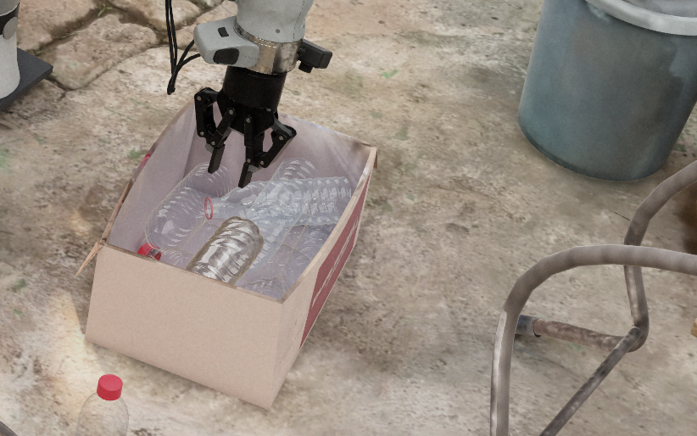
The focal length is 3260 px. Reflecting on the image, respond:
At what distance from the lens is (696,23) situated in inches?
180.08

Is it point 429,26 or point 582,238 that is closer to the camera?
point 582,238

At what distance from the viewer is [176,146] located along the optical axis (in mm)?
4444

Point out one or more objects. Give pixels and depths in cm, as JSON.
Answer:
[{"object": "grey plastic bucket", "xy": [597, 120], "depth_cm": 469.5}]

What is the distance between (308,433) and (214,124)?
42.3cm

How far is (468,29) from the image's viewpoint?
5022 millimetres

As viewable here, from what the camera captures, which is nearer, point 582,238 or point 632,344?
point 632,344

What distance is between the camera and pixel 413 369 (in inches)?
171.71

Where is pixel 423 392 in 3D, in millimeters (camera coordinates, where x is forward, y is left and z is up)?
(4329, -100, -232)

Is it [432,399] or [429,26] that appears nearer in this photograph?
[432,399]

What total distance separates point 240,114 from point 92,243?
1.425 feet

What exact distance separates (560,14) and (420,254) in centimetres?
41.3

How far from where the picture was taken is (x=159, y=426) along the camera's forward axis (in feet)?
13.76

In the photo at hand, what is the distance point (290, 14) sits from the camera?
4.00 meters

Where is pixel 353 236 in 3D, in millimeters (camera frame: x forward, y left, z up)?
(4478, -6, -25)

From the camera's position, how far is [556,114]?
15.506ft

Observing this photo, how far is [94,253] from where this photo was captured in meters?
4.18

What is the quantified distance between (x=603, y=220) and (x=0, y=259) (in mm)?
889
